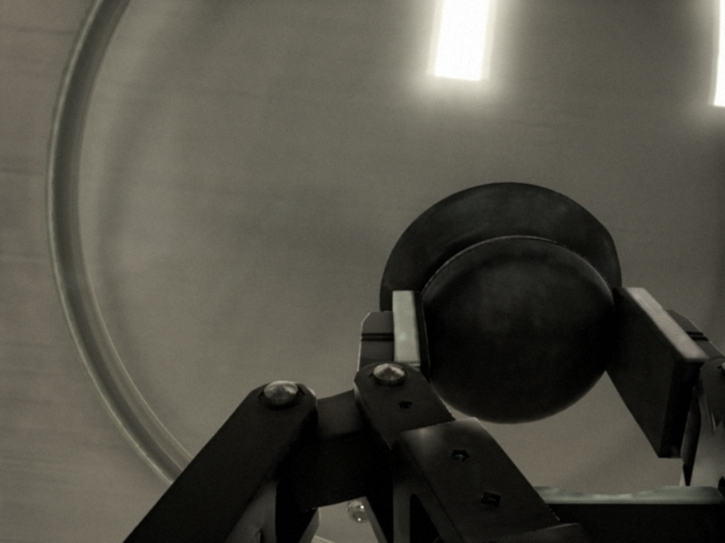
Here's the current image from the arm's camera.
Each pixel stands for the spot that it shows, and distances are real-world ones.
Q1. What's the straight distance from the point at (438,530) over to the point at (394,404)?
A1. 29 mm

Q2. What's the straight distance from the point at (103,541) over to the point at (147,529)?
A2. 227 mm

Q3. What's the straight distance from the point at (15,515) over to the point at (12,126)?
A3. 157 mm

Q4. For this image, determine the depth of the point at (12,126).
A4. 226 mm

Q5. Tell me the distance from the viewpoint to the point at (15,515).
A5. 281 mm

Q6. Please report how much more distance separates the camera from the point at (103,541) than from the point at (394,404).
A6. 172 mm

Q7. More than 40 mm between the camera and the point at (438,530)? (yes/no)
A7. Yes

